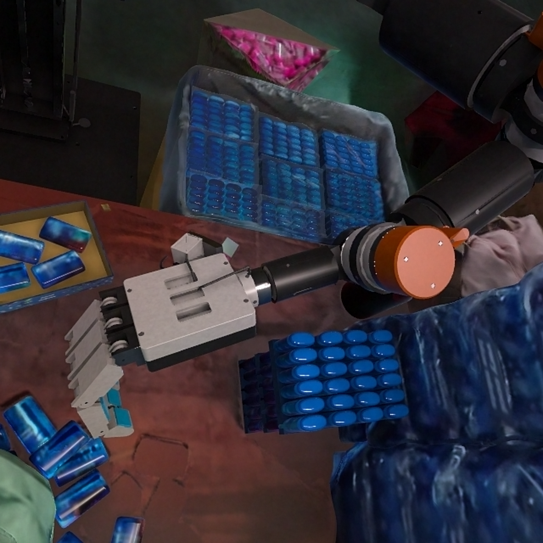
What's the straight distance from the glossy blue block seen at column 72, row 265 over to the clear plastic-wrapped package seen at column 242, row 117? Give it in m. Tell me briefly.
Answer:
My estimate is 0.593 m.
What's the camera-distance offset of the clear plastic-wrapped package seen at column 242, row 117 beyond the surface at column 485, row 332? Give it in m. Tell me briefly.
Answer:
Something like 0.541 m.
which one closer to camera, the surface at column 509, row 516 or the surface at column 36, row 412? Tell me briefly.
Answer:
The surface at column 509, row 516 sits closer.
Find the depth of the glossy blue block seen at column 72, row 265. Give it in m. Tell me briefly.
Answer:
I'd say 0.611 m.
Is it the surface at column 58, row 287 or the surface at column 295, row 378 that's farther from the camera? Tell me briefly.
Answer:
The surface at column 58, row 287 lies farther out.
